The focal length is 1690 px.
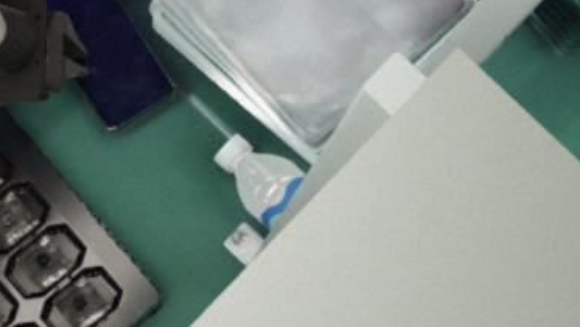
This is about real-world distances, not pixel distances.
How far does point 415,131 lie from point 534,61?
729 millimetres

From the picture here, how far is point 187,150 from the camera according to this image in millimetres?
1623

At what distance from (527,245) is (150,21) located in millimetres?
747

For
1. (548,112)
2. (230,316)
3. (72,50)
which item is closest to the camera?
(230,316)

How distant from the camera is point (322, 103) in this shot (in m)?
1.572

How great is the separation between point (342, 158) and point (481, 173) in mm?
171

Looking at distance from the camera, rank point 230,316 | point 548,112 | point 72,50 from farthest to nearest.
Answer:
1. point 548,112
2. point 72,50
3. point 230,316

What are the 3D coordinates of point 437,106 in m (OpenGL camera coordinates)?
(0.086, 0.033, -0.985)

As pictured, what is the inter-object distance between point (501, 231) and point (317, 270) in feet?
0.360

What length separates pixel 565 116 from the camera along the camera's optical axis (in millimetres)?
1677

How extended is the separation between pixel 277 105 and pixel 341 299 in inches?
24.44

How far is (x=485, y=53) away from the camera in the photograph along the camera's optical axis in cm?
126.7

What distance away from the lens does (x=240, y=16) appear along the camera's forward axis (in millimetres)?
1579

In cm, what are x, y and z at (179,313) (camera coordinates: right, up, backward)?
(-10.4, -14.1, -159.1)

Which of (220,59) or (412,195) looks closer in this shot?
(412,195)

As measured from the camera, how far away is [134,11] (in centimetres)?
164.5

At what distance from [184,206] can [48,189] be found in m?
0.129

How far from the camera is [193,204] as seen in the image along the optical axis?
1.613 m

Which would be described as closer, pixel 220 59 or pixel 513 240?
pixel 513 240

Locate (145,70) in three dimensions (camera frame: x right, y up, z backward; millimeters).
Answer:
(-139, 89, -1622)

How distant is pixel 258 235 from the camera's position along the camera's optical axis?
1.613 meters

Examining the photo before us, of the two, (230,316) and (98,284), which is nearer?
(230,316)

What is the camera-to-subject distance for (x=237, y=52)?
5.158ft
